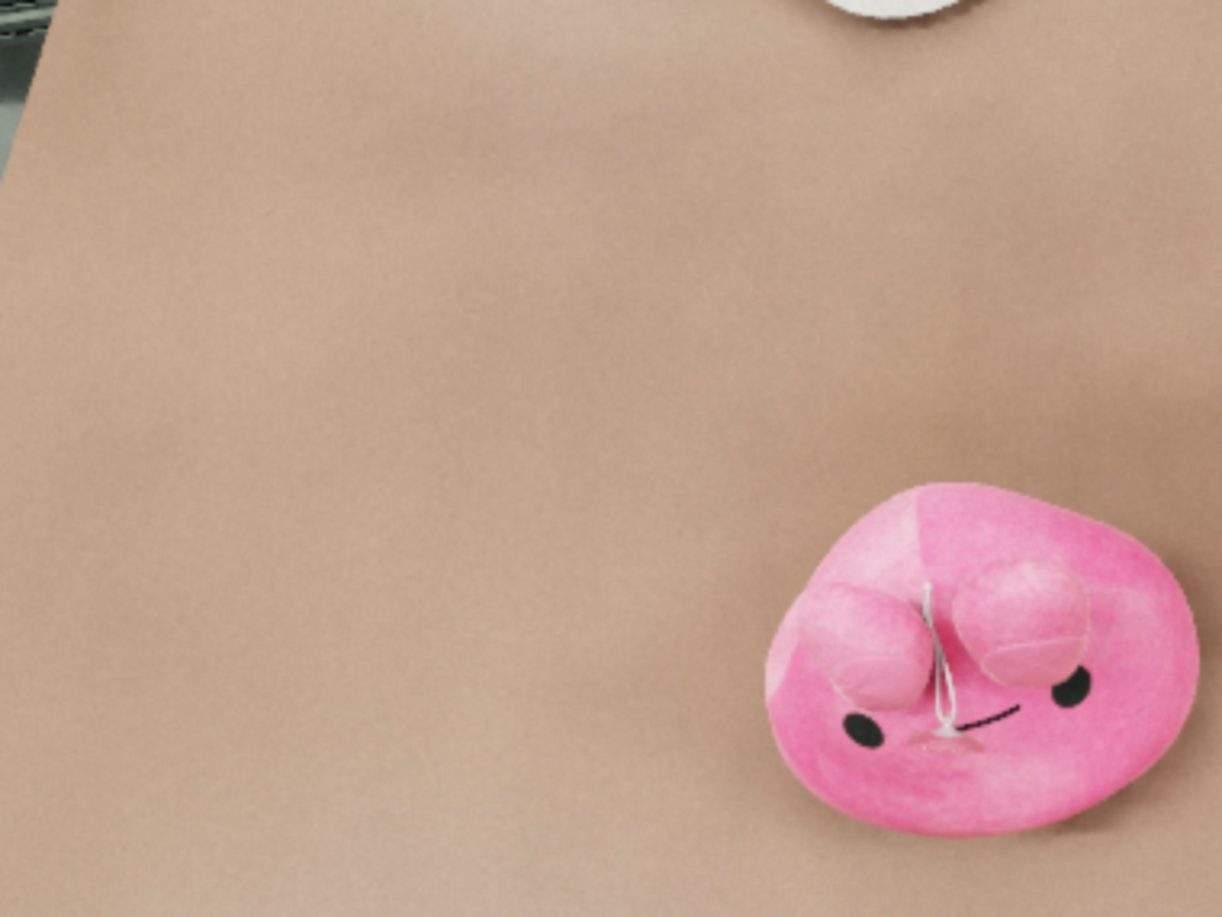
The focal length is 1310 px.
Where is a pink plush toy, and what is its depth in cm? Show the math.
Position in the image: (947, 706)
Edges: (927, 836), (1039, 502)
Span in the image = √((1039 - 927)² + (836 - 502)²) = 352 px
Physical span ≈ 15.4 cm
Distance = focal length × physical span / span in the image = 1310 × 15.4 / 352 = 57.3 cm
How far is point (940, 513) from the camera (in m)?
0.553
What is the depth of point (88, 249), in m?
0.931
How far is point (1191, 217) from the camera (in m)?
0.743
